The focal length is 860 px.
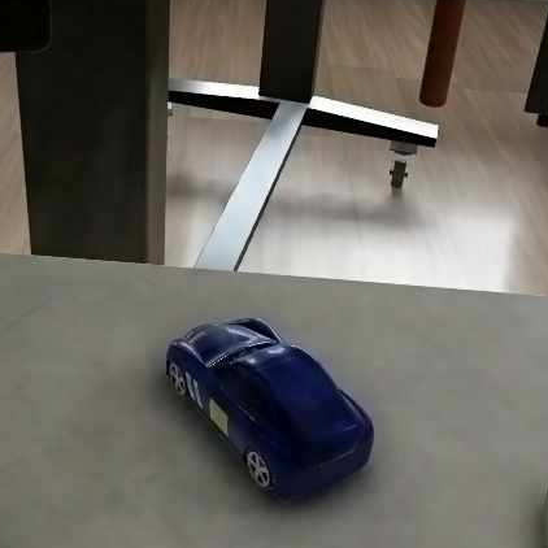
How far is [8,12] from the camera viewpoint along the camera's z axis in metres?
0.18

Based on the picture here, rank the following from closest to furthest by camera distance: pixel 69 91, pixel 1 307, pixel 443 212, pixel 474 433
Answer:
pixel 474 433 < pixel 1 307 < pixel 69 91 < pixel 443 212

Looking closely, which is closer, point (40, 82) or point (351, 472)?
point (351, 472)

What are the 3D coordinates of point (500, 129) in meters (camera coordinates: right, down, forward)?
(0.545, -0.348, 2.073)

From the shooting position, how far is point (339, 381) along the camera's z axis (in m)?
0.26

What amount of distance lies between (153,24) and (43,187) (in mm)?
171

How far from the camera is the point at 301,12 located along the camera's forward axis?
1.63 m

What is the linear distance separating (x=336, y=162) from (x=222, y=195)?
11.72 inches

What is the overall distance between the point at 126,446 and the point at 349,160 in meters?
1.66

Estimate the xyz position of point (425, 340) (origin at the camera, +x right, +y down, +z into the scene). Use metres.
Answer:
(0.050, 0.022, 0.284)

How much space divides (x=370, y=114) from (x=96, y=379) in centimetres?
153.2

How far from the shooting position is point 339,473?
0.22 metres

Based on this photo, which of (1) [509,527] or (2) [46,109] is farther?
(2) [46,109]

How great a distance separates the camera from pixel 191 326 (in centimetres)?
28.2

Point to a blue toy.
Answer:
(279, 388)

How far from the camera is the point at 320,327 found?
0.29m

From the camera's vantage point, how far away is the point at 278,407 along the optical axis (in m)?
0.22

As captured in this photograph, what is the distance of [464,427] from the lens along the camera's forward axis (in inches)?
9.80
